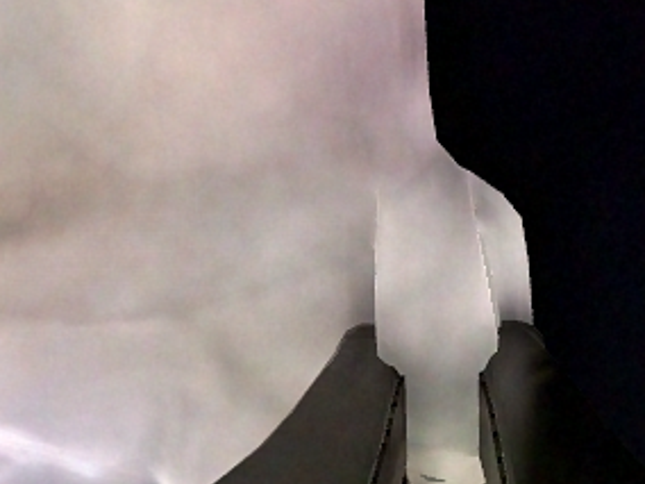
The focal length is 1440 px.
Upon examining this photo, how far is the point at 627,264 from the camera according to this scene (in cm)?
13.7

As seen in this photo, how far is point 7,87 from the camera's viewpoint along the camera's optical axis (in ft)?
0.422

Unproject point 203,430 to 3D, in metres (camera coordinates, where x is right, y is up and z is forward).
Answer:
(-0.011, -0.018, 0.142)

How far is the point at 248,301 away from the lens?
0.132 m

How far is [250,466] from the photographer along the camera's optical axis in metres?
0.096

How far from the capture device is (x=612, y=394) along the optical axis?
0.145m

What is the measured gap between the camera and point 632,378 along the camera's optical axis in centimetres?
14.4

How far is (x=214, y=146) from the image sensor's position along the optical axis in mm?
127

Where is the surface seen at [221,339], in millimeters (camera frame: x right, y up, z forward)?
(-9, -9, 135)

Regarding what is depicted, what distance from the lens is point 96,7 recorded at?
12.2cm

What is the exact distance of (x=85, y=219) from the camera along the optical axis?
133 millimetres

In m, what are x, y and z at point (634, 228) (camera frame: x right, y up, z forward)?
(0.030, 0.001, 0.135)
